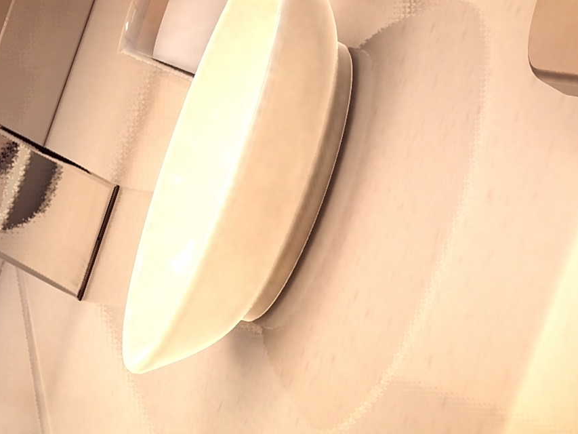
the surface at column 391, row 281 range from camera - 12 in.
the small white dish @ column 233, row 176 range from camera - 13 in.
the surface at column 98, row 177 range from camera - 28 in.
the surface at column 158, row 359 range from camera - 14 in.
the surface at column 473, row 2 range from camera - 12 in.
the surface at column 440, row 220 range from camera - 11 in.
